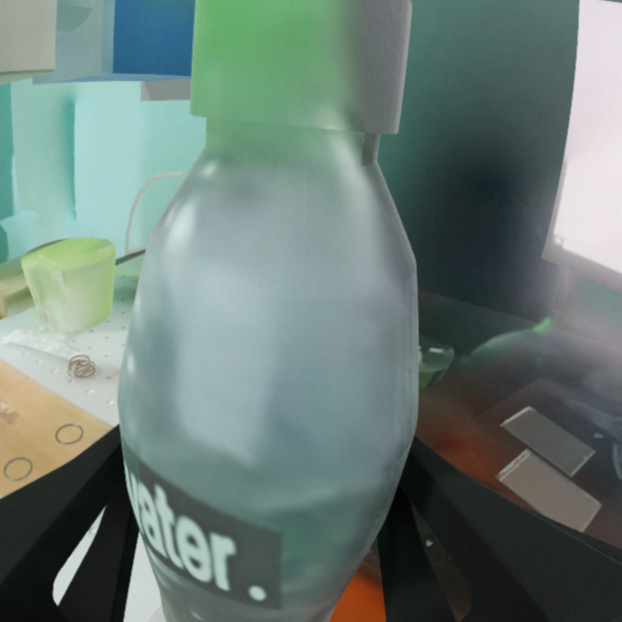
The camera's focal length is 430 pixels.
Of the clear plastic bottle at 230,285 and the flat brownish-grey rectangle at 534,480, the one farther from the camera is the flat brownish-grey rectangle.
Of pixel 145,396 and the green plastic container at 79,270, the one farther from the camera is the green plastic container at 79,270.
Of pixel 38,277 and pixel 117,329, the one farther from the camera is pixel 117,329.
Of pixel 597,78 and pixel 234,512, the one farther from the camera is pixel 597,78.
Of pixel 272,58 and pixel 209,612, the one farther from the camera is pixel 209,612.
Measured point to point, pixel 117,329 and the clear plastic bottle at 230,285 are sixteen inches apart.
